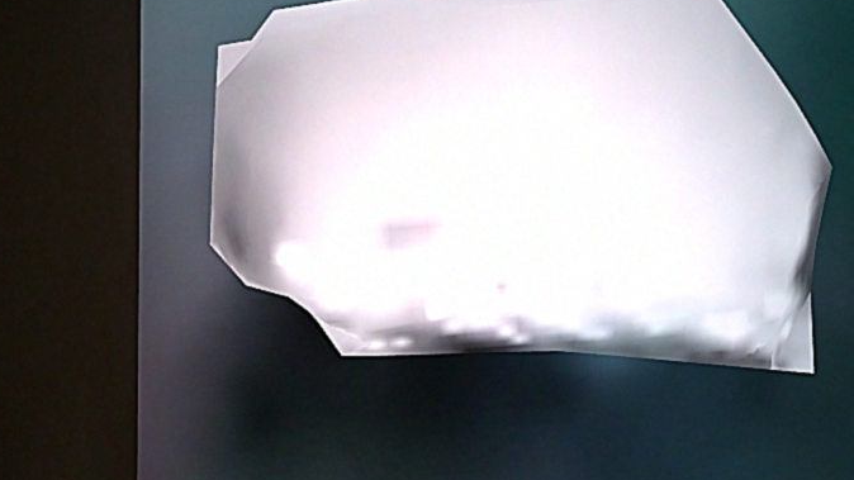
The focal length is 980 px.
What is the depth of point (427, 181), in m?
0.255
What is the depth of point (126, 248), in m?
0.277
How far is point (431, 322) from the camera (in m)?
0.265
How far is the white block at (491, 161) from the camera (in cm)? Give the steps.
True size ≈ 16.7 cm
Endpoints: (213, 151), (829, 174)
Size in the image = √((829 − 213)² + (174 − 151)²) = 616 px
Depth = focal length × true size ÷ size in the image = 980 × 16.7 ÷ 616 = 26.6 cm
